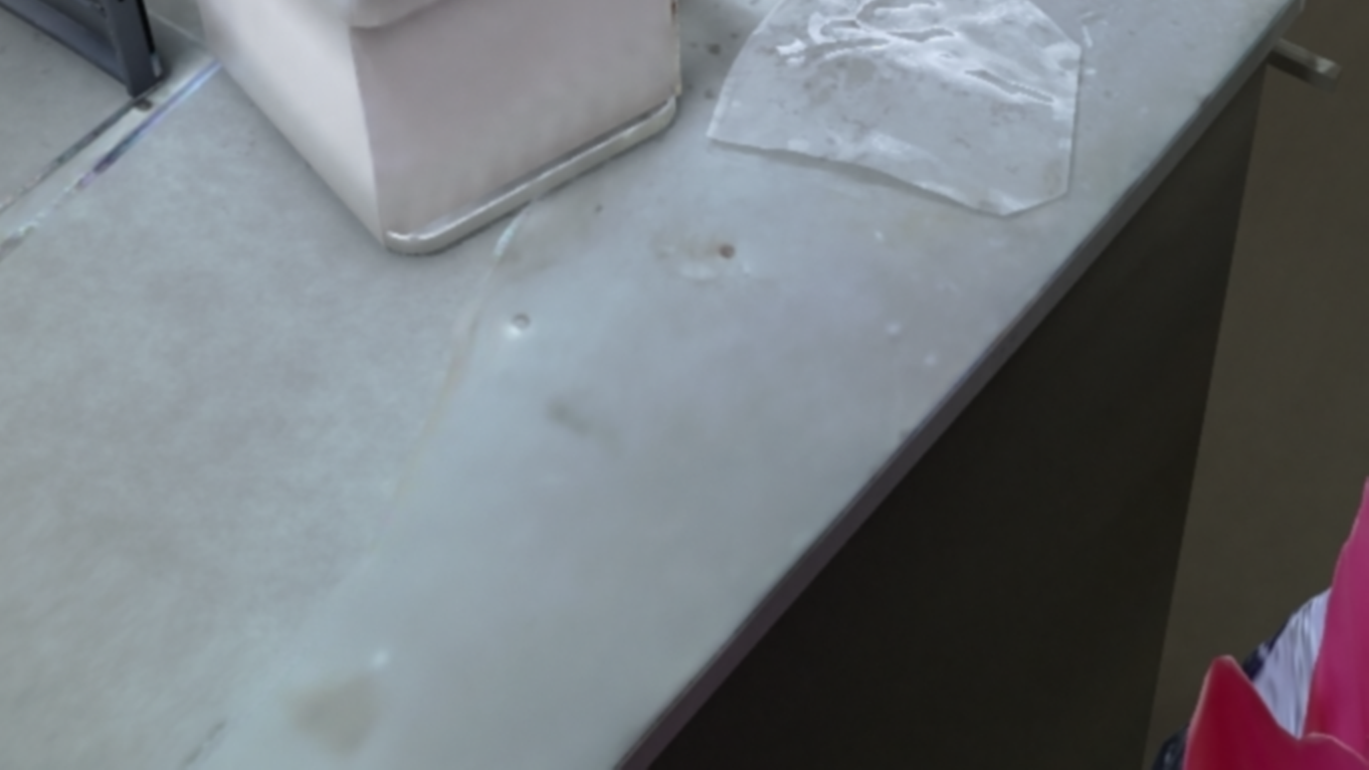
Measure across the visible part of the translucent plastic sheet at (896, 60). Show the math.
True span ~ 14.4 cm
Edge pixels: (760, 24), (1075, 108)
Span in pixels = sqrt((1075 - 760)**2 + (108 - 24)**2) = 326 px
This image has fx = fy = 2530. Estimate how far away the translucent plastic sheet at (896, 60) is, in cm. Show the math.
Distance = focal length * true span / span in pixels = 2530 * 14.4 / 326 = 111.8 cm
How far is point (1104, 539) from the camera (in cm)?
129.9
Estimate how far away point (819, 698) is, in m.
1.059
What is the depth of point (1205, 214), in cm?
119.1
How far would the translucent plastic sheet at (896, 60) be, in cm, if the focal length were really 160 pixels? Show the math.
Distance = focal length * true span / span in pixels = 160 * 14.4 / 326 = 7.1 cm
